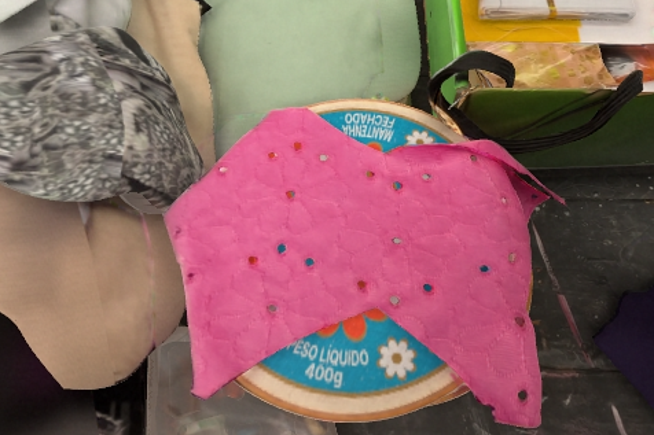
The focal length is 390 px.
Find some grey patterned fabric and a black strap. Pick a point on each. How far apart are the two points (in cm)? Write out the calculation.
Grey patterned fabric: at (98, 118), depth ≈ 16.5 cm
Black strap: at (458, 125), depth ≈ 17.6 cm
Gap in the image plane ≈ 15.4 cm
Depth gap = 17.6 - 16.5 = 1.1 cm
Distance = √(gap in the image plane² + depth gap²) = √(15.4² + 1.1²) = 15.4 cm
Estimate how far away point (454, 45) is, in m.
0.179
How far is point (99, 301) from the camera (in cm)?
17.7
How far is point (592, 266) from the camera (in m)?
0.243
